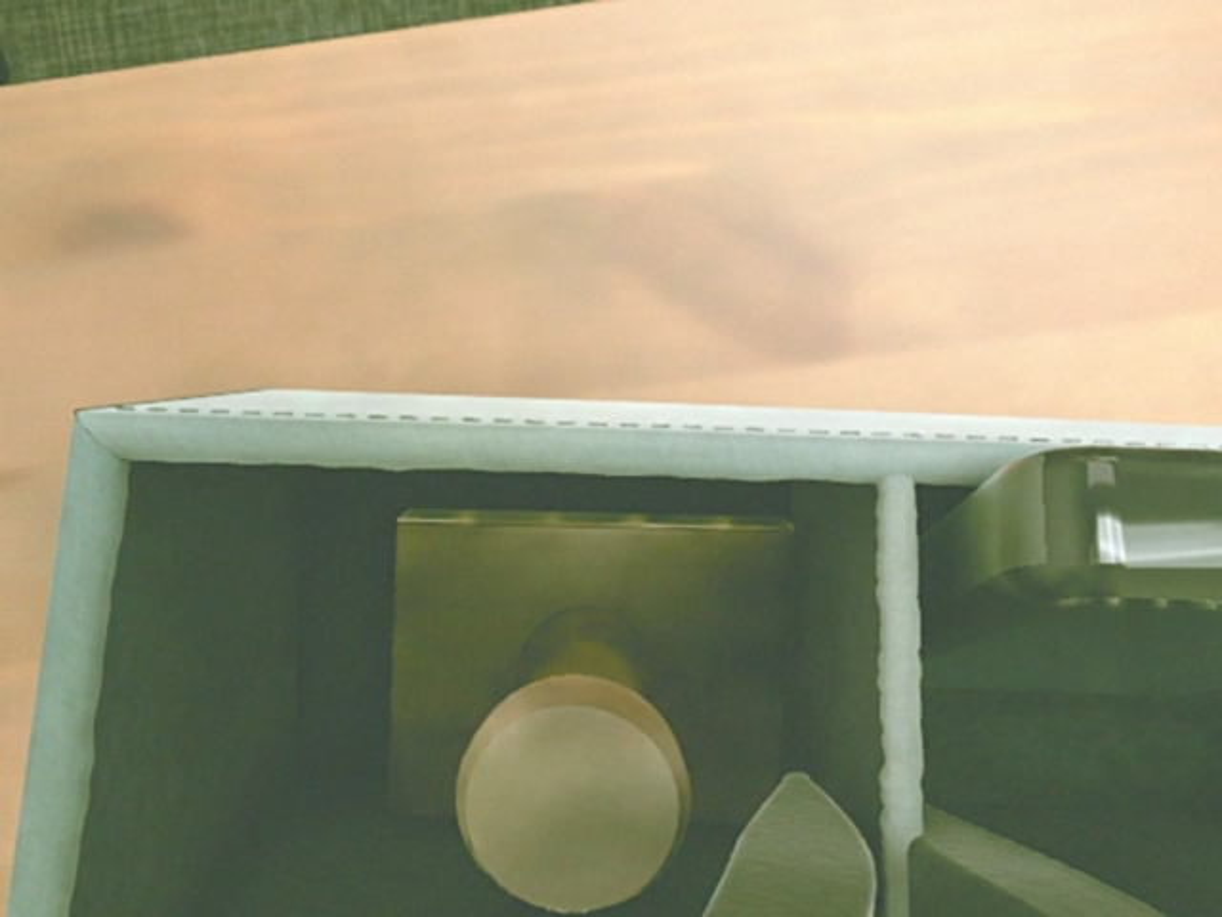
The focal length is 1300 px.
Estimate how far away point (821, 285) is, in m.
0.291
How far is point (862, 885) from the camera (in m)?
0.113
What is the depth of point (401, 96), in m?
0.289
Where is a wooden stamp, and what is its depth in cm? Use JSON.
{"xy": [613, 692], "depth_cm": 14.8}
